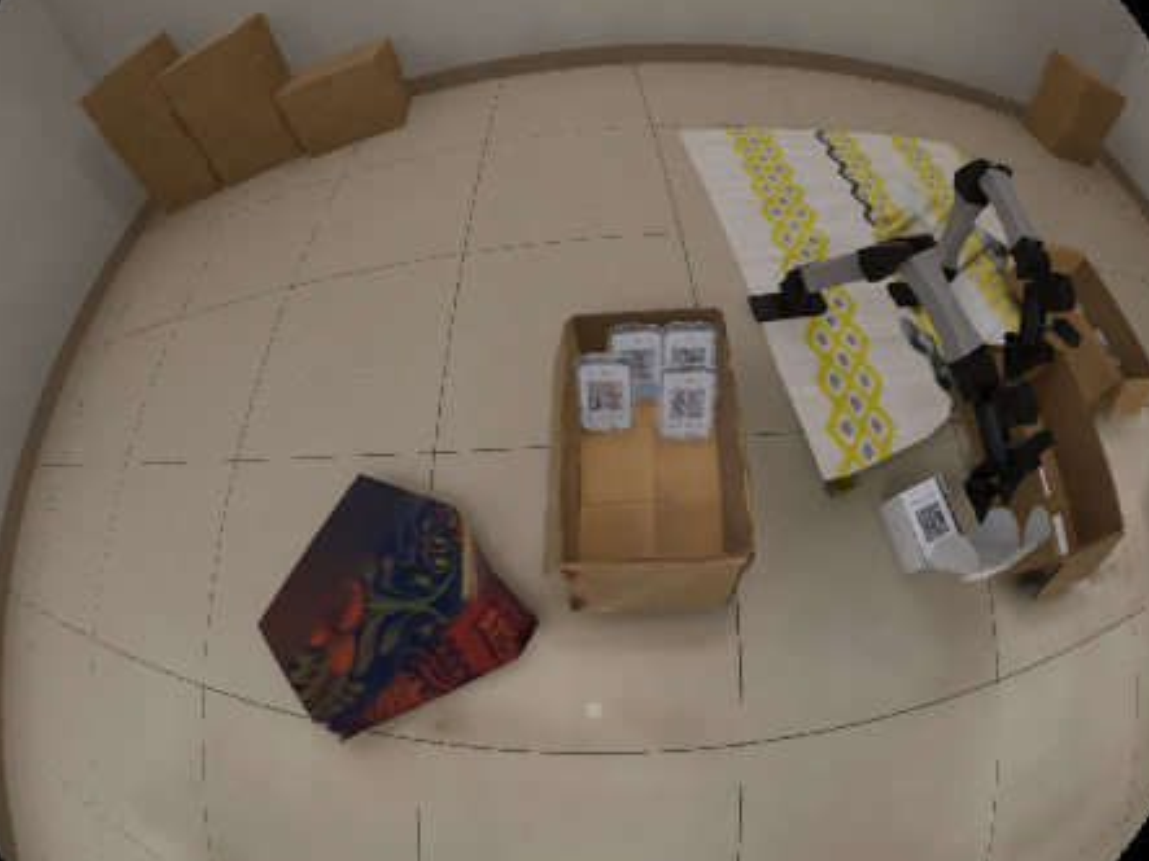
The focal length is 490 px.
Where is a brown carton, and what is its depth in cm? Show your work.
Position in the image: (698, 538)
Edges: (547, 463), (746, 456)
Size in the image = √((746 − 547)² + (463 − 456)²) = 199 px
Real size ≈ 33.8 cm
Distance = focal length × real size ÷ size in the image = 490 × 33.8 ÷ 199 = 83.2 cm
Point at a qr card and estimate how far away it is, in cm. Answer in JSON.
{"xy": [924, 507], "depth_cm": 75.7}
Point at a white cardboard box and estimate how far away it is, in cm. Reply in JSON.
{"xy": [981, 553], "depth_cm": 62.0}
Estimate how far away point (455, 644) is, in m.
0.79
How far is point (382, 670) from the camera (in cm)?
78.1
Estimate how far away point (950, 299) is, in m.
0.58
